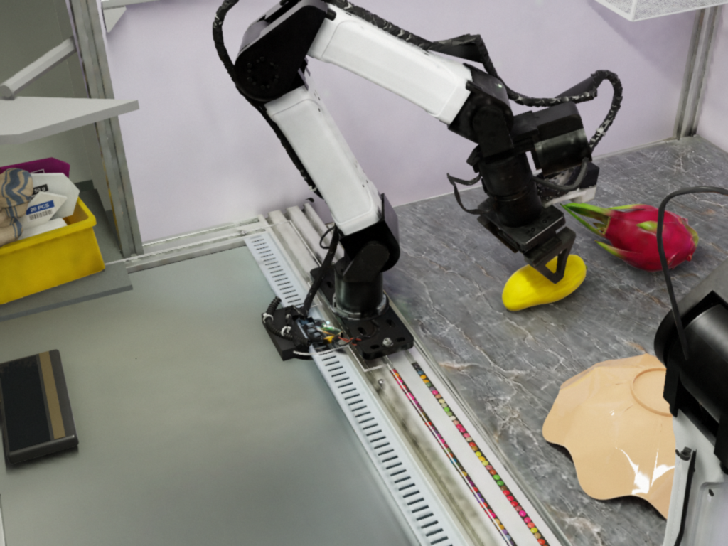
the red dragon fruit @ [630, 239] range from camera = 127 centimeters
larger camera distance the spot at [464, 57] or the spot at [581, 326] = The spot at [581, 326]
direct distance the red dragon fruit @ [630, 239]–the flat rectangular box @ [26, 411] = 81 centimeters
